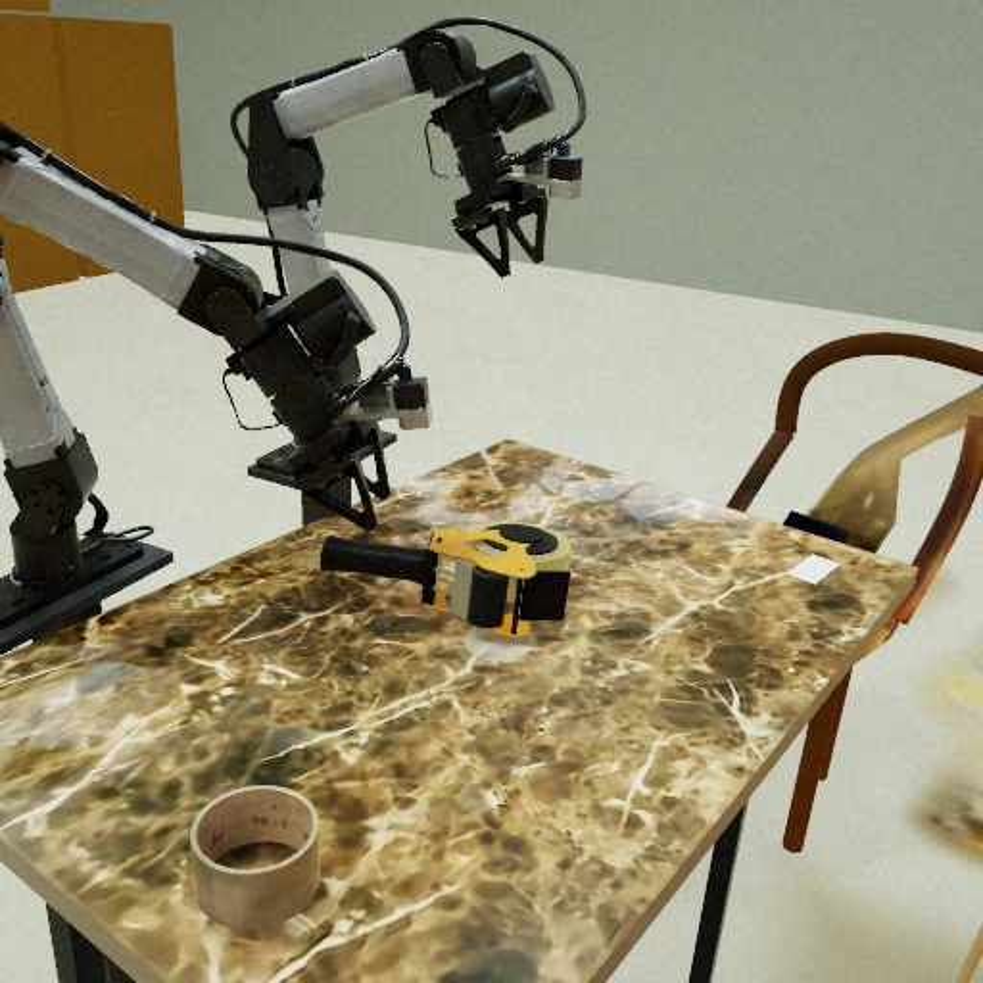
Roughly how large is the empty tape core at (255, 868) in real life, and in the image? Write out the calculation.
Actual size ≈ 9.5 cm
Edge pixels: (252, 787), (258, 929)
Size in the image = √((258 − 252)² + (929 − 787)²) = 142 px
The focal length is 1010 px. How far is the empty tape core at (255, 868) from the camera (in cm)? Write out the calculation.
Depth = focal length × actual size ÷ size in the image = 1010 × 9.5 ÷ 142 = 67.6 cm
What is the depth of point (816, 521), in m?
1.83
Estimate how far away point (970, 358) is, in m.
1.82
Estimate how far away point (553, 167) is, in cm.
115.5
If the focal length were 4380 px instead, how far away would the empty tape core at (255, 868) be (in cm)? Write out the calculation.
Depth = focal length × actual size ÷ size in the image = 4380 × 9.5 ÷ 142 = 293.0 cm
